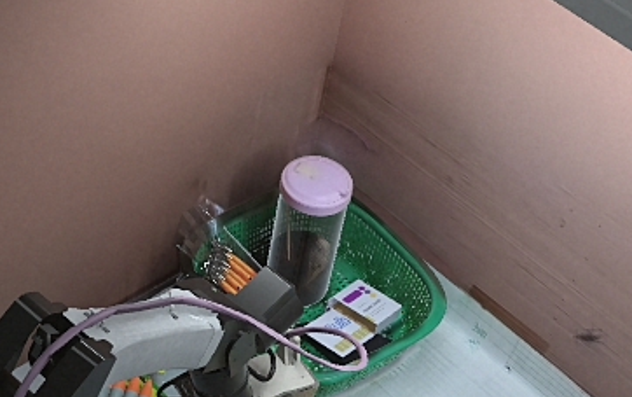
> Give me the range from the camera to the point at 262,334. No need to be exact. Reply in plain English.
I'd estimate 1.2 m.
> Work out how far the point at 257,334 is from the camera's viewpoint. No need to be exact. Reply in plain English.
The camera is 1.2 m from the point at 257,334.
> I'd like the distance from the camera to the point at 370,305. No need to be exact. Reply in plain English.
Somewhere near 1.6 m.
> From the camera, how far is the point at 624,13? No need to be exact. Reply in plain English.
Roughly 1.0 m.
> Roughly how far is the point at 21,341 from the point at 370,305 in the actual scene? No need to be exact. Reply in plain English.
Approximately 0.7 m.
